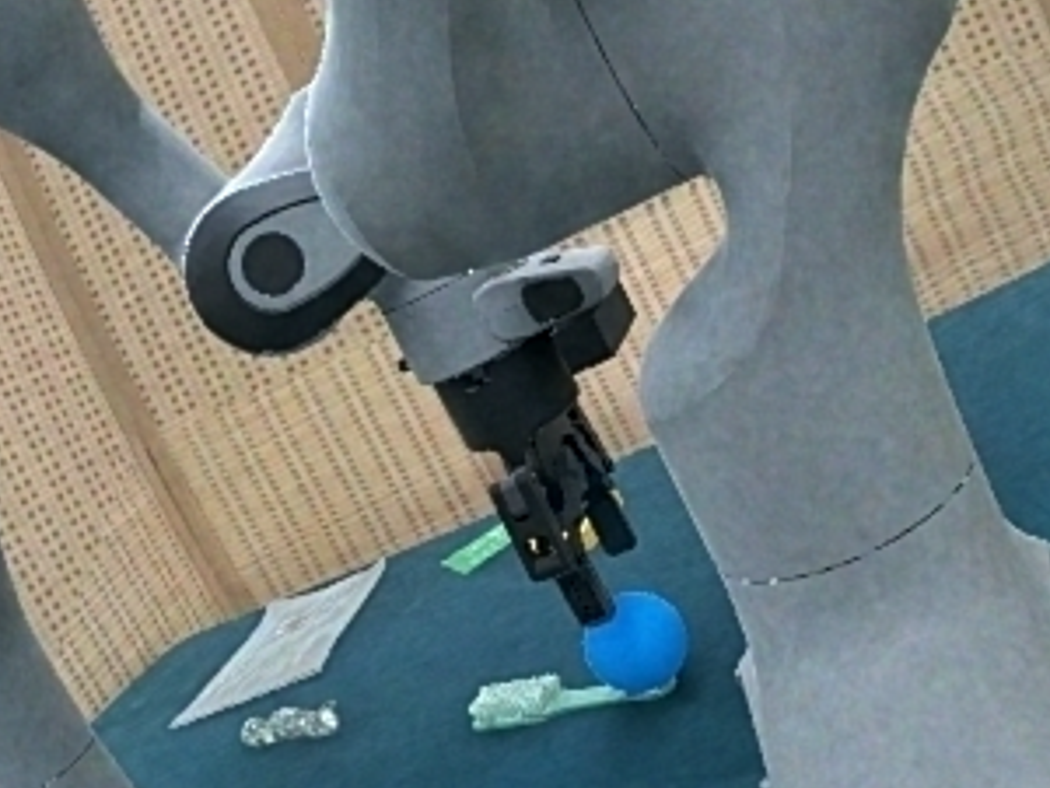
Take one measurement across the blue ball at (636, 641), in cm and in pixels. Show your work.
Physical size ≈ 6.1 cm
Edge pixels: (600, 679), (671, 607)
Size in pixels = √((671 - 600)² + (679 - 607)²) = 101 px
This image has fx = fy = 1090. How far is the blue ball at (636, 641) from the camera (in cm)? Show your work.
Distance from the camera = focal length × physical size / size in pixels = 1090 × 6.1 / 101 = 65.8 cm
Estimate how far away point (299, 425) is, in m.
1.476
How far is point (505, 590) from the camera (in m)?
0.968
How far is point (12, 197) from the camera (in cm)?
141.0
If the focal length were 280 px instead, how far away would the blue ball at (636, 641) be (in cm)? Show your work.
Distance from the camera = focal length × physical size / size in pixels = 280 × 6.1 / 101 = 16.9 cm
